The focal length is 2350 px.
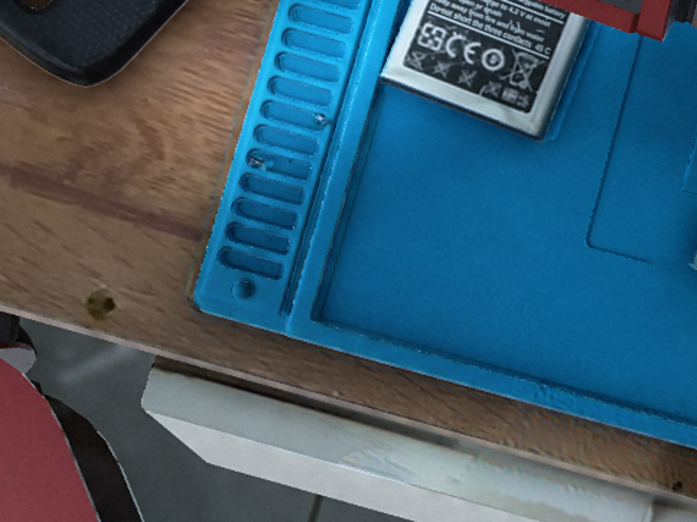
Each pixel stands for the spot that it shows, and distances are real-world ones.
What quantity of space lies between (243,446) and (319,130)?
0.295 feet

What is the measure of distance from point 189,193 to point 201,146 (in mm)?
13

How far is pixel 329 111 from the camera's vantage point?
0.593 m

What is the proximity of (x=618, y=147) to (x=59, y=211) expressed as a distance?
0.142 metres

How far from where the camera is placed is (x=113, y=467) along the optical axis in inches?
49.76

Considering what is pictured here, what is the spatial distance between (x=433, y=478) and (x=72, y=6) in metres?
0.151

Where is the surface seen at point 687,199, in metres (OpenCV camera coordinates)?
(0.085, -0.015, 0.587)

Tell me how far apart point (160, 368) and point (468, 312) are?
0.082 metres

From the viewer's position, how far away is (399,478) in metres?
0.595

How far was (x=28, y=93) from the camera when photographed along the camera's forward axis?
604 millimetres

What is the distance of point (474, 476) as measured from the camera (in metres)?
0.594

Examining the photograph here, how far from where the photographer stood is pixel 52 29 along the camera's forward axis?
600 millimetres

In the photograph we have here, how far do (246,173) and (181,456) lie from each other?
84.4cm

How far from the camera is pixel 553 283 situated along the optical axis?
0.584 m

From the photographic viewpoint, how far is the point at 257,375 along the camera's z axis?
58.7cm

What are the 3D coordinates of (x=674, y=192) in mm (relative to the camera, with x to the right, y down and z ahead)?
(82, -17, 587)

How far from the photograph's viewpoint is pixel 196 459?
142.0cm

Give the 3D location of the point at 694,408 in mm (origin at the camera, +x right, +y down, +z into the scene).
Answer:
(85, 36, 576)
